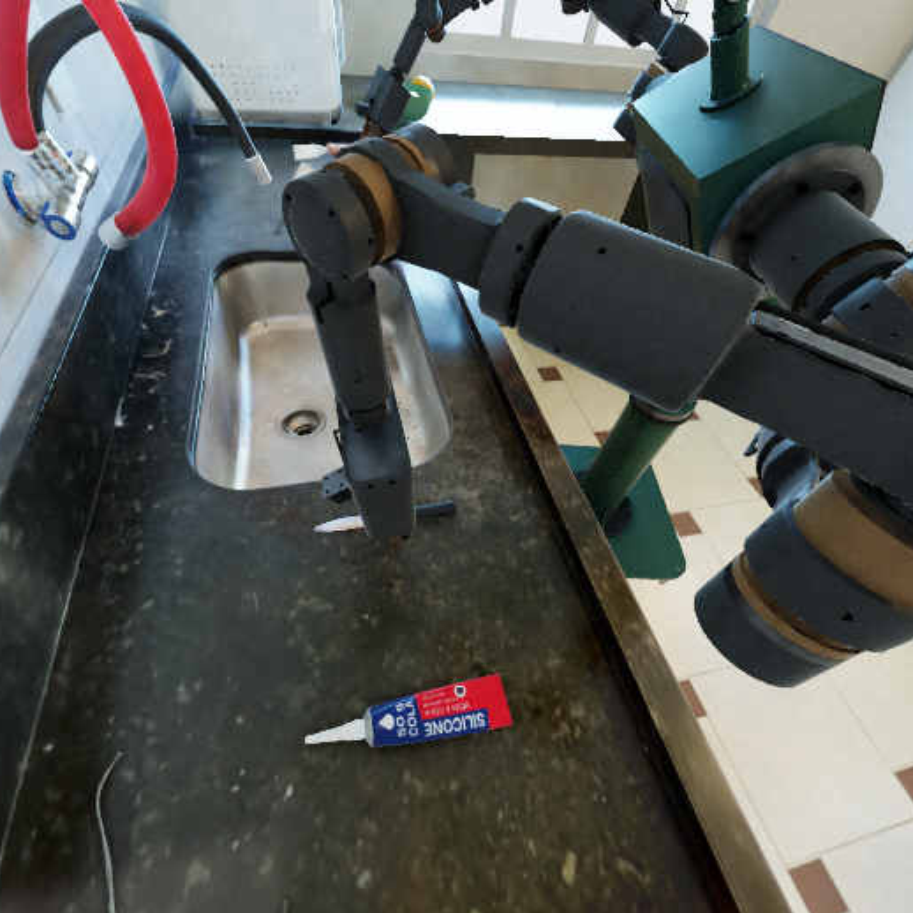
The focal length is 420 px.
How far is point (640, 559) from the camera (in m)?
1.231
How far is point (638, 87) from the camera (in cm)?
81.9
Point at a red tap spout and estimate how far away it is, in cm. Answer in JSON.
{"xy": [115, 231], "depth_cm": 41.1}
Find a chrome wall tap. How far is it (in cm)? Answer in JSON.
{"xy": [57, 170], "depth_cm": 41.5}
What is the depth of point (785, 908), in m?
0.299
